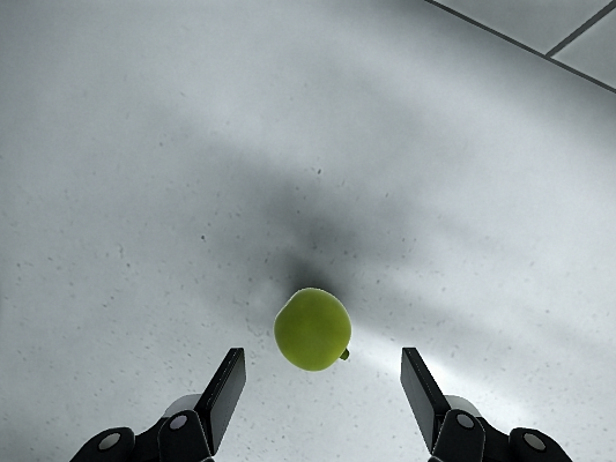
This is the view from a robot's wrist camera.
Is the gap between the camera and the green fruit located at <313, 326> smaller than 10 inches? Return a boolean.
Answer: True
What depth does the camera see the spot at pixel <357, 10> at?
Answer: 7.9 inches.
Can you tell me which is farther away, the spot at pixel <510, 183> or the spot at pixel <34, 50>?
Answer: The spot at pixel <34, 50>.
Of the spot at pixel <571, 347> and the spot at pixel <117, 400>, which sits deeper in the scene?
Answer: The spot at pixel <117, 400>.
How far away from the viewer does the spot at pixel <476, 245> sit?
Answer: 7.7 inches.
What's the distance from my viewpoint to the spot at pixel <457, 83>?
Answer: 7.6 inches.
